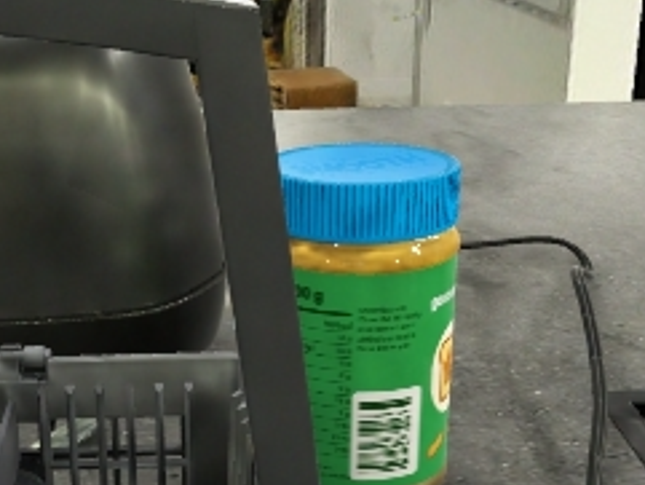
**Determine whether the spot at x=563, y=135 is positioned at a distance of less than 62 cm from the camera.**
No

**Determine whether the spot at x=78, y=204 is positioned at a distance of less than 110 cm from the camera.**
Yes

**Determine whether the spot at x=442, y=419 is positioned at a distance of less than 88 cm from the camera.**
Yes

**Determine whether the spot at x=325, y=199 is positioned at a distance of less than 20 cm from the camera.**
No

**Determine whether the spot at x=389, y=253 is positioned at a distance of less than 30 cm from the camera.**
No

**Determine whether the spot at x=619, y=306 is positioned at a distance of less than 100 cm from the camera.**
Yes

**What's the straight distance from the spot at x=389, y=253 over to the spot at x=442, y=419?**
Approximately 7.6 cm

